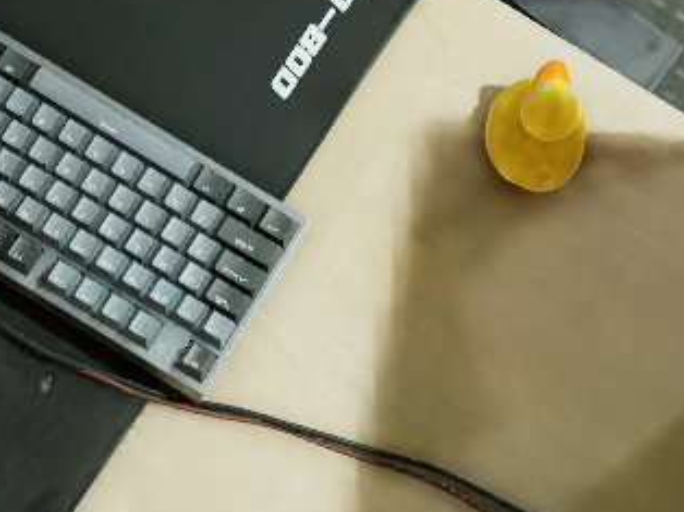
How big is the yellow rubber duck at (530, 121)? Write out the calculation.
Actual span: about 7.4 cm
Endpoints: (516, 80), (554, 187)
Span in the image = sqrt((554 - 516)^2 + (187 - 80)^2) = 114 px
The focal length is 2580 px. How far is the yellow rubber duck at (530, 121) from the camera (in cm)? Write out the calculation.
Distance = focal length * actual span / span in the image = 2580 * 7.4 / 114 = 167.5 cm
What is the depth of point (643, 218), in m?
1.64
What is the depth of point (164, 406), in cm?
157.7
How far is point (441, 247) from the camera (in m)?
1.62
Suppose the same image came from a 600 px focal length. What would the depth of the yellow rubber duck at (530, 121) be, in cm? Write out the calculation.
Distance = focal length * actual span / span in the image = 600 * 7.4 / 114 = 38.9 cm
